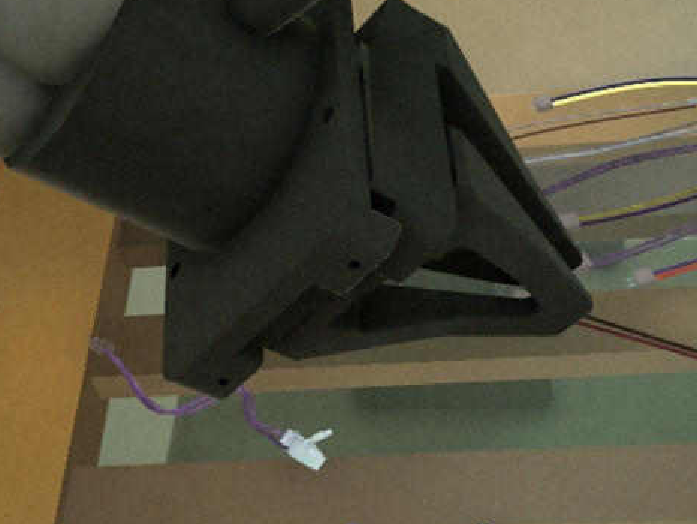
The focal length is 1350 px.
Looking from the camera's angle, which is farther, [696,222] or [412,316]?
[696,222]

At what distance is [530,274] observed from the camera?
1.048 ft

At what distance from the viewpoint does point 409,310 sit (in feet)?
1.066

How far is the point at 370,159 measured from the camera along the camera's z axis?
26.2cm

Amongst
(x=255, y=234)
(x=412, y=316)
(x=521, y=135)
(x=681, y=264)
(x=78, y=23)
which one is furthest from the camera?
(x=521, y=135)

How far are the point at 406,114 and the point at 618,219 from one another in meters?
0.159

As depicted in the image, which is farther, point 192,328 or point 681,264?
point 681,264

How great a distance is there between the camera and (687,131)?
44.4 centimetres

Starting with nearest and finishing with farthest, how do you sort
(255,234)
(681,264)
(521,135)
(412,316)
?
(255,234) → (412,316) → (681,264) → (521,135)

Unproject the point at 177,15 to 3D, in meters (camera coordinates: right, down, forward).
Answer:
(-0.033, -0.047, 0.261)

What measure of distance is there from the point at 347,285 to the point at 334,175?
0.070 feet

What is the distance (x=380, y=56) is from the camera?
11.62 inches

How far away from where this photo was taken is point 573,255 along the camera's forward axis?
347 mm

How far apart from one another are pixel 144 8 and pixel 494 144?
0.320ft

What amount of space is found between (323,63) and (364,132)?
22 millimetres

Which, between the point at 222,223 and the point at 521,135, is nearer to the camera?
the point at 222,223

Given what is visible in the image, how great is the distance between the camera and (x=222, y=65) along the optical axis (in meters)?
0.265

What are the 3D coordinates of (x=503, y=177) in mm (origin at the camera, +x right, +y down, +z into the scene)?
(37, -20, 326)

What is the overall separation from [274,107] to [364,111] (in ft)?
0.059

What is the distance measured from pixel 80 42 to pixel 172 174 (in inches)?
1.26

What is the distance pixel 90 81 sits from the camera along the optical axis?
0.254 m

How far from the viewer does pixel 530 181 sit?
0.329 m

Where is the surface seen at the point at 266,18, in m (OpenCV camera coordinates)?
(-0.016, -0.048, 0.268)
